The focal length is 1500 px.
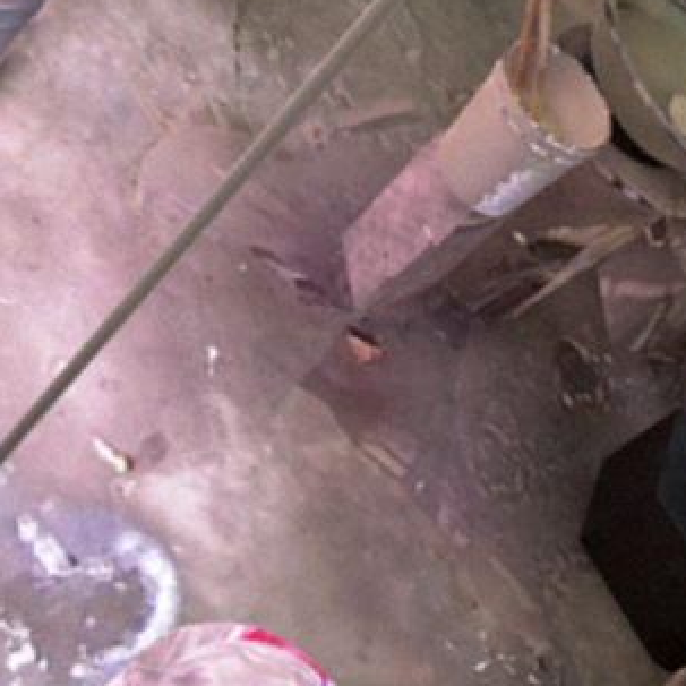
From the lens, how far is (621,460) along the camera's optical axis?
3258 millimetres

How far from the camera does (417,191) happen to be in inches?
121.50

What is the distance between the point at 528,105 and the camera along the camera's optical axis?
2.951m

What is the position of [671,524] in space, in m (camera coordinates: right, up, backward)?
(0.669, -0.366, -2.990)

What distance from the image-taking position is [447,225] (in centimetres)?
301.5

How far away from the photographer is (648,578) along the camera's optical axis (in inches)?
120.79

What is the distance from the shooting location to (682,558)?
2989 mm

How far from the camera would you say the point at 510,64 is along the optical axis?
2.901 meters

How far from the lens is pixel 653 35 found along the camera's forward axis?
316.8 cm

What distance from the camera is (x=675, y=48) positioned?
3.193 m

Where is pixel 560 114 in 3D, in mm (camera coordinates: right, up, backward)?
(429, 448, -2971)
